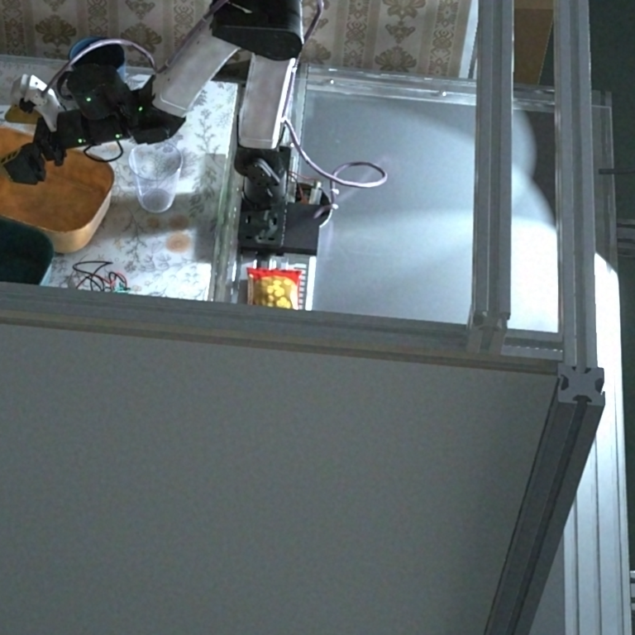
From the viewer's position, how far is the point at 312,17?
2935mm

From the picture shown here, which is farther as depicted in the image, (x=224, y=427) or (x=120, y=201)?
(x=120, y=201)

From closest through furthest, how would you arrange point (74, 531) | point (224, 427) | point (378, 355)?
point (378, 355), point (224, 427), point (74, 531)

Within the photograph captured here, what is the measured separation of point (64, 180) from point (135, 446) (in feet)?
4.053

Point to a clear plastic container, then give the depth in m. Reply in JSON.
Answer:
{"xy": [146, 173], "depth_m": 2.810}

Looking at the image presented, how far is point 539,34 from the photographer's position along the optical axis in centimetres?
319.2

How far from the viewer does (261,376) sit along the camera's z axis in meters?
1.555

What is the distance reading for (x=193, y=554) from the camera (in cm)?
181.2

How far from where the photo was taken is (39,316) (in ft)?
5.033

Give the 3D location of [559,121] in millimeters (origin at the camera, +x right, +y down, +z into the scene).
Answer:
(227, -184, 1703)

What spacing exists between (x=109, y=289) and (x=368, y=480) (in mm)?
1112

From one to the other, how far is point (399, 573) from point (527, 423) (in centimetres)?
29.9

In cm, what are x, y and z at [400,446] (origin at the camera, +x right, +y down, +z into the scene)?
(7.4, 11.5, 162.6)

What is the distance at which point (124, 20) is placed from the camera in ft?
9.743

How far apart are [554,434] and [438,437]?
0.114 meters

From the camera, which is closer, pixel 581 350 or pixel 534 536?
pixel 581 350

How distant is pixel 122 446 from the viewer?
1661mm

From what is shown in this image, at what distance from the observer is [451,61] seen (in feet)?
9.816
